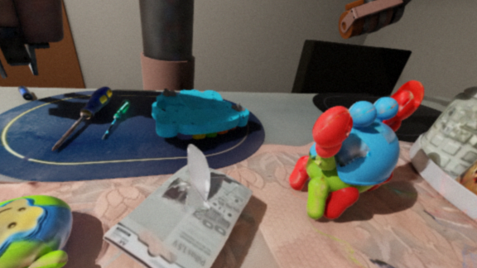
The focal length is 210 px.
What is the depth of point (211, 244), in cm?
17.1
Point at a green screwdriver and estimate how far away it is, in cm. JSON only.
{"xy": [122, 109], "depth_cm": 37.7}
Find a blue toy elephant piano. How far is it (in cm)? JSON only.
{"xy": [177, 122], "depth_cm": 31.3}
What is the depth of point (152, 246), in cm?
16.4
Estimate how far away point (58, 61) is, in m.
1.658
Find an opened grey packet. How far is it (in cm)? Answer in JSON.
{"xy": [169, 220], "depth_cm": 18.2}
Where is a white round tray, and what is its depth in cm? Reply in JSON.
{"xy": [422, 162], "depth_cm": 33.6}
